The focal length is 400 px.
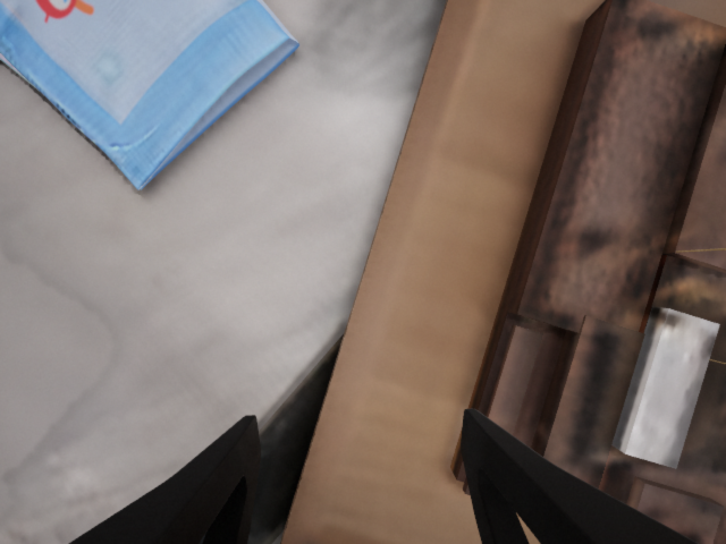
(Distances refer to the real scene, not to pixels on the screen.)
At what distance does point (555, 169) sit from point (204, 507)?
0.229m

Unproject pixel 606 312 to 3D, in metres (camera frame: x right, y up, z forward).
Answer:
(0.133, -0.022, 0.221)

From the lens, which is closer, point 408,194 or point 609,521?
point 609,521

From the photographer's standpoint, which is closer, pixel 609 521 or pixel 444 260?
pixel 609 521

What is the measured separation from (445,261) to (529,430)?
0.357 feet

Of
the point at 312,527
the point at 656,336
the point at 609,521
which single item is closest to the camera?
the point at 609,521

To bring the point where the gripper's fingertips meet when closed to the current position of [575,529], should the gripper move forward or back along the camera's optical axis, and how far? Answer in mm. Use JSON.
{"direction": "back", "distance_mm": 53}

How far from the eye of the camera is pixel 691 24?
0.729 ft

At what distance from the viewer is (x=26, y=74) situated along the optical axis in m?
0.228

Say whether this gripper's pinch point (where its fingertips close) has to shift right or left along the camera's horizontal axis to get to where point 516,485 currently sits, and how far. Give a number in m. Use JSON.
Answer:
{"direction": "right", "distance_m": 0.029}

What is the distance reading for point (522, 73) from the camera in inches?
9.71

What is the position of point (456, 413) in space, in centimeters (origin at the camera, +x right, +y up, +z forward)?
(5.7, -8.6, 24.6)

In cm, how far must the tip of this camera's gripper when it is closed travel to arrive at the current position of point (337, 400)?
13.8

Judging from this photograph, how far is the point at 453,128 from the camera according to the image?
0.804 feet

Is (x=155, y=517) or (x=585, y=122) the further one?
(x=585, y=122)

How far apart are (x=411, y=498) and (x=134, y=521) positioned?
8.66 inches

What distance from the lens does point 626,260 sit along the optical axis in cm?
22.2

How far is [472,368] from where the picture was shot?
24.6cm

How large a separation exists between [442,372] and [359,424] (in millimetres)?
60

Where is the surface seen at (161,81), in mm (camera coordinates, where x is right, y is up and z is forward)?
(-113, 107, 227)

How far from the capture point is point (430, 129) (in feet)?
0.802

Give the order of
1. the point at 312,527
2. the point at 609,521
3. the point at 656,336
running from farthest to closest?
the point at 312,527 > the point at 656,336 > the point at 609,521

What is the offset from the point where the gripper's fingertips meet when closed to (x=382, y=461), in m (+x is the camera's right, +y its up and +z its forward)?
(0.012, -0.072, 0.135)

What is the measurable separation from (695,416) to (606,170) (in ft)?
0.475

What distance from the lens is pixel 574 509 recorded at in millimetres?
61

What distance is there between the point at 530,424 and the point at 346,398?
10.8cm

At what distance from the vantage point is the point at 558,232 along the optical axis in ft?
0.722
